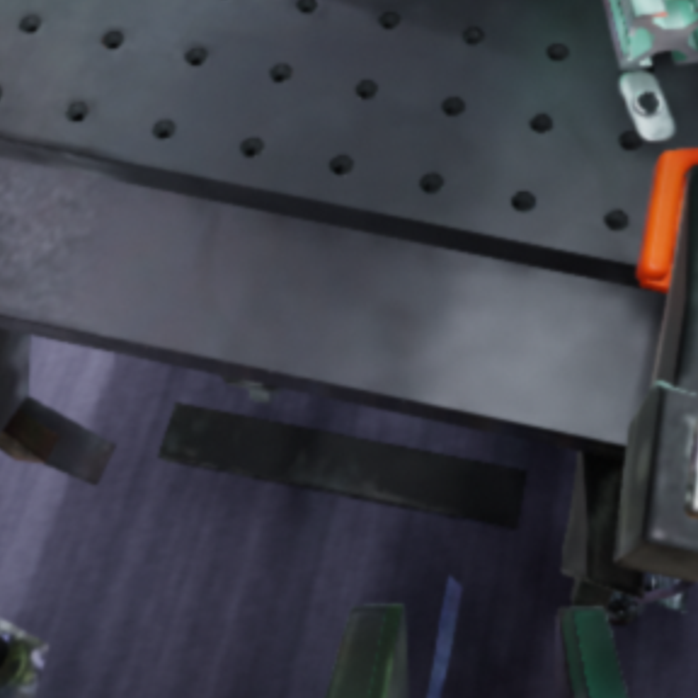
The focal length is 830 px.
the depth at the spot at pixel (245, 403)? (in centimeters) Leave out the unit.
111.7
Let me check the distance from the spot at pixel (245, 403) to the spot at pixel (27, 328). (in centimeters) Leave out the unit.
87.3
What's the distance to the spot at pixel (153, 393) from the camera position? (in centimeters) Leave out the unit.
113.9
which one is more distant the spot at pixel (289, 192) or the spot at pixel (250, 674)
spot at pixel (250, 674)
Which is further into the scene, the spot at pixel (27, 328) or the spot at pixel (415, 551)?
spot at pixel (415, 551)
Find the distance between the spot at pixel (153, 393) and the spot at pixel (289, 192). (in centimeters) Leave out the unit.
94.6
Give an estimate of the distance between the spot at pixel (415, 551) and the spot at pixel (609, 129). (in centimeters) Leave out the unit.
86.5
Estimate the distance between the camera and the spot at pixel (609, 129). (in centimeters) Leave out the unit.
21.8
